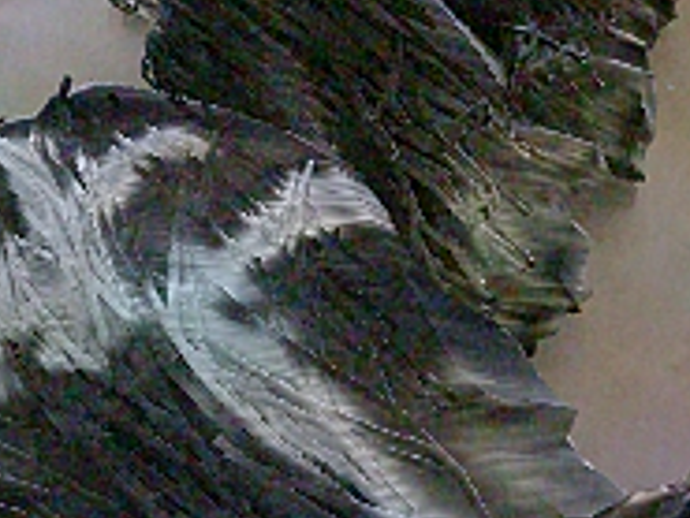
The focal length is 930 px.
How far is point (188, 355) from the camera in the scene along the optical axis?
10.7 cm

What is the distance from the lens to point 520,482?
12.7 centimetres

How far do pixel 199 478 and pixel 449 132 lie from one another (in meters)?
0.08

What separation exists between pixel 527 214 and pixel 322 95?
42 mm

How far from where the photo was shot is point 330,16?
0.17 m

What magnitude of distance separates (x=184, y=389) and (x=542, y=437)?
0.234 ft

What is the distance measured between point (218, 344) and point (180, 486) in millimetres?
18

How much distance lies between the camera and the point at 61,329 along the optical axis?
119mm

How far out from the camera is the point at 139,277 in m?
0.11

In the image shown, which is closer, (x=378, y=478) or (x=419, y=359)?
(x=378, y=478)

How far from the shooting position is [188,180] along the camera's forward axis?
133 millimetres

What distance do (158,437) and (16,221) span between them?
0.146ft

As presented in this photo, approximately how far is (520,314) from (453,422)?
0.07m

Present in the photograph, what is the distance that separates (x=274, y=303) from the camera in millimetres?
121

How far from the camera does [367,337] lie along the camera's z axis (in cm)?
12.5

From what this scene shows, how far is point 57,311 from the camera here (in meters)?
0.12

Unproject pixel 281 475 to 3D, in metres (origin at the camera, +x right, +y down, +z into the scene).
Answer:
(-0.007, 0.025, 0.105)

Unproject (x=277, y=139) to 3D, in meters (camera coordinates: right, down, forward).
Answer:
(-0.012, -0.020, 0.160)

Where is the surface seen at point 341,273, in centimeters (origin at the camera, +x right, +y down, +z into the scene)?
(-0.1, 0.2, 13.6)
